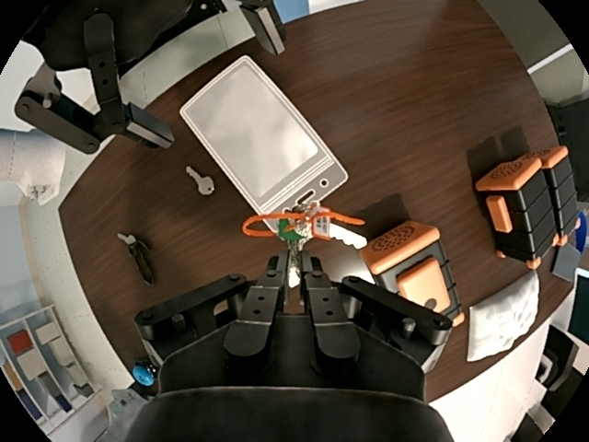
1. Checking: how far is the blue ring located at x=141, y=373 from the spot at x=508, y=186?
Around 69 cm.
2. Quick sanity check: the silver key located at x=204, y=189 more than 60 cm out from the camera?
No.
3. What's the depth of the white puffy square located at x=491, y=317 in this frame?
The depth is 24 cm.
